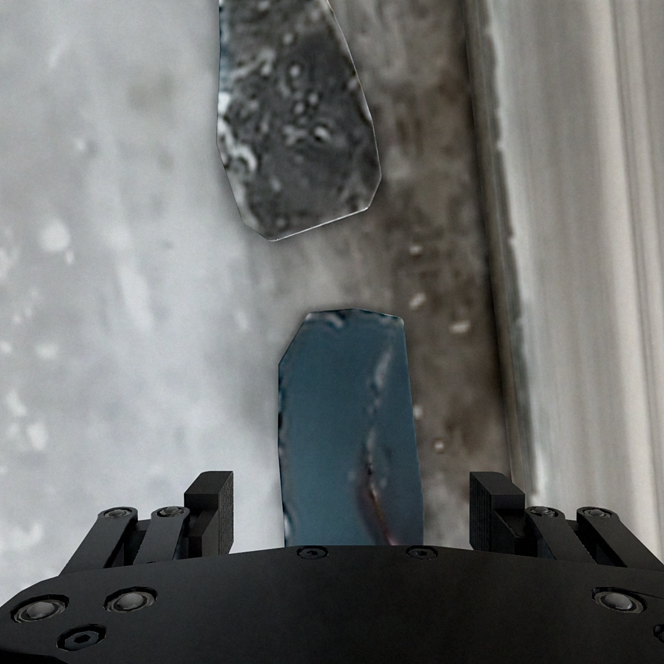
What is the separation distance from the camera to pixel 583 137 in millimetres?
141

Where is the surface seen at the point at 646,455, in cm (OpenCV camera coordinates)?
(8.4, 3.3, 14.5)

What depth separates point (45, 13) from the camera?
0.171 m

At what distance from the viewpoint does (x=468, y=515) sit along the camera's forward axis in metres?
0.171

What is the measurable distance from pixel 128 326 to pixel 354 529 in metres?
0.098

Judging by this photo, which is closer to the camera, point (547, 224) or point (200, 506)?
point (200, 506)

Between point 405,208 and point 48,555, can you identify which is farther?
point 48,555

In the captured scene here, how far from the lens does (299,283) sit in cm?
17.0

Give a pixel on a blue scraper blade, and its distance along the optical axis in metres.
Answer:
(340, 464), 0.170 metres

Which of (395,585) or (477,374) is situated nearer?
(395,585)

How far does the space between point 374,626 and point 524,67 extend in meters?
0.143

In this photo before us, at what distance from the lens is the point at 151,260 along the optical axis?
0.572 feet

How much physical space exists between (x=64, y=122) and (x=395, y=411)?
0.140 metres

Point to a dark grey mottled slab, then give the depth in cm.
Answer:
(306,99), 15.2 cm

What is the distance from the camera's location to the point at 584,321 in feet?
0.479

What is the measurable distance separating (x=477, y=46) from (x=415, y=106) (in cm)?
2.3

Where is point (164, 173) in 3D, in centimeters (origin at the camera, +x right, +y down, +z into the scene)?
(-5.3, -5.0, 17.2)

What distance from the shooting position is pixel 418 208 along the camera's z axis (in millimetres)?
165

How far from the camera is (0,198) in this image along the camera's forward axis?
0.177 meters
